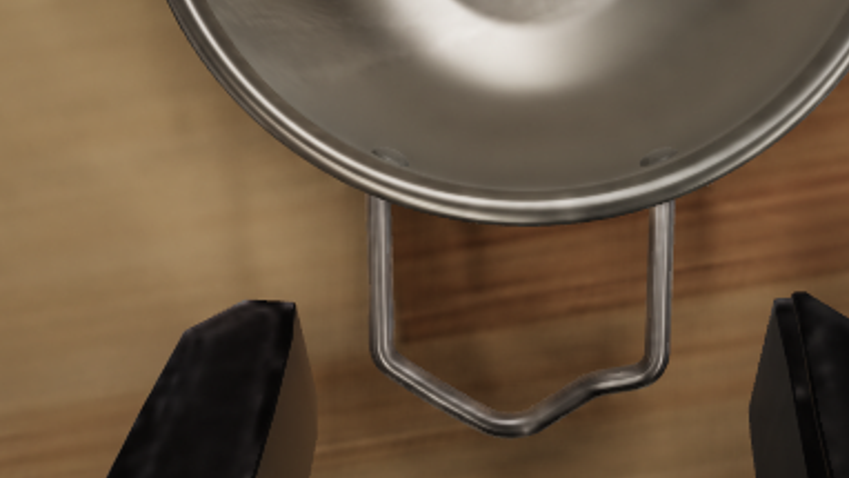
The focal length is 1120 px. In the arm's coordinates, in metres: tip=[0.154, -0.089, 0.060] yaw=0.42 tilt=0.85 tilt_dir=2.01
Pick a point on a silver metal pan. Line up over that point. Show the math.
Silver metal pan: pixel (490, 14)
Going straight down, the gripper lands at: (528, 332)
Offset right in the picture ≈ -0.006 m
Offset up in the picture ≈ 0.045 m
Picture right, in the arm's axes = (cos(yaw), sin(yaw)) = (cos(0.42), sin(0.42)) = (0.913, 0.408)
Picture up, in the arm's axes = (-sin(yaw), cos(yaw)) = (-0.408, 0.913)
Move = offset right × picture right + offset up × picture up = -0.006 × (0.913, 0.408) + 0.045 × (-0.408, 0.913) = (-0.024, 0.039) m
Goal = tip + move = (0.154, -0.089) + (-0.024, 0.039) = (0.130, -0.050) m
Length of the move = √((-0.024)² + 0.039²) = 0.046 m
Already lined up (within 0.02 m)? 0.046 ≥ 0.02, so no
